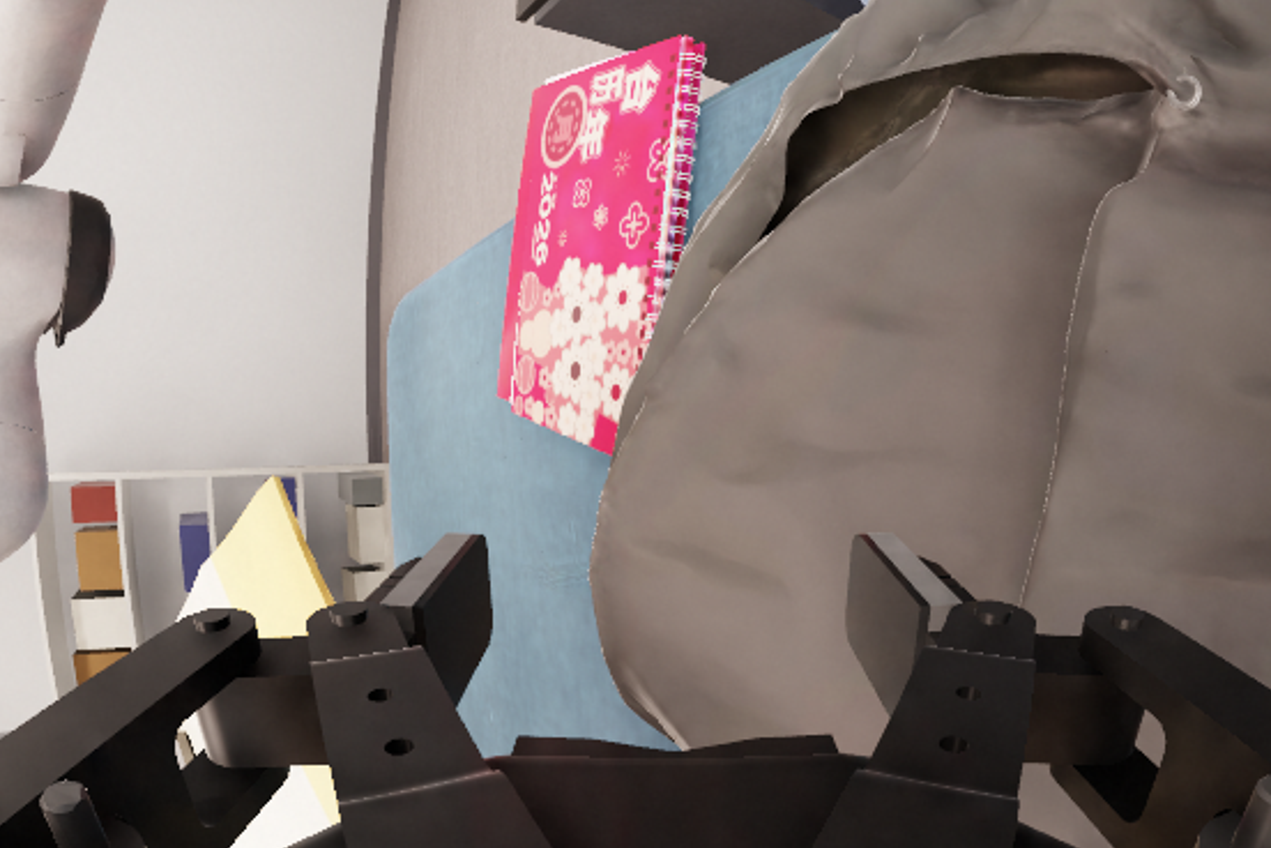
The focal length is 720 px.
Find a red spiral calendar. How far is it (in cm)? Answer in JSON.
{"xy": [602, 155], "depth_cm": 36.4}
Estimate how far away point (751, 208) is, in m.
0.258
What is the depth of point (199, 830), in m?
0.062
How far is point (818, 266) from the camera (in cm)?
21.5
